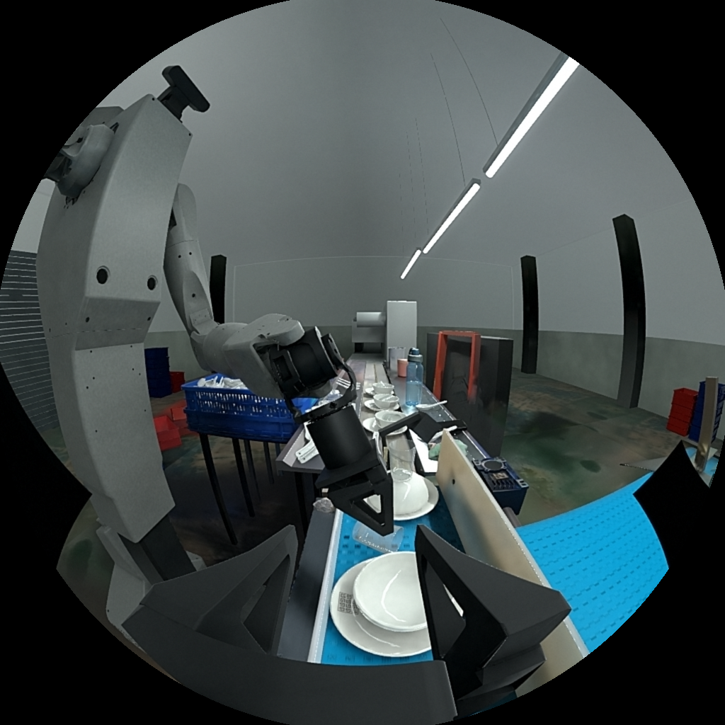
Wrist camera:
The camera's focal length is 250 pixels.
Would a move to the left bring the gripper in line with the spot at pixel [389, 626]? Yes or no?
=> No
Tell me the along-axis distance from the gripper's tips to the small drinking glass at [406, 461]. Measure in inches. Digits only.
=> 11.6
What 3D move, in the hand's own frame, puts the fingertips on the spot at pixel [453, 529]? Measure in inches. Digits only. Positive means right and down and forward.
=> 6.1, 8.7, 8.8
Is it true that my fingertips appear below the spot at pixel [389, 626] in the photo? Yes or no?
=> No
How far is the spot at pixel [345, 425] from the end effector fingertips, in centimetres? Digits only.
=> 15.4
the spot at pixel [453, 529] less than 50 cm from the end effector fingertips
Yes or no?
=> Yes
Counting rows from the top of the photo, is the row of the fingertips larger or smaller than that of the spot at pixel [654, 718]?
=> Smaller
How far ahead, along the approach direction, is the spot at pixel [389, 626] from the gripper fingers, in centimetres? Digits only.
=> 3.1
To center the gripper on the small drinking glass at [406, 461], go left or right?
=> right
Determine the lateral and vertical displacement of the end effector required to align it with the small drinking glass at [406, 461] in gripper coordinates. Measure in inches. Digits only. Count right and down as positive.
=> 3.0, 4.6
